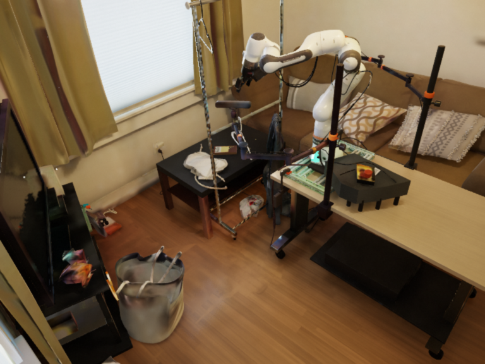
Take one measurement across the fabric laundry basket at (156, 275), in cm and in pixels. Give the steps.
Actual size ~ 51.0 cm
Edge pixels: (149, 255), (151, 342)
Size in pixels = sqrt((151 - 149)**2 + (342 - 255)**2) = 87 px
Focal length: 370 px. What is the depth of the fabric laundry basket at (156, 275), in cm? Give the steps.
Distance = focal length * actual size / size in pixels = 370 * 51.0 / 87 = 216.9 cm
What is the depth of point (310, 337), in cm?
215.0
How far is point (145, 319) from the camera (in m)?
2.122
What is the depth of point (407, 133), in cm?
278.7
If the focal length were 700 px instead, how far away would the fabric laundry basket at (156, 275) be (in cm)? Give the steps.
Distance = focal length * actual size / size in pixels = 700 * 51.0 / 87 = 410.3 cm
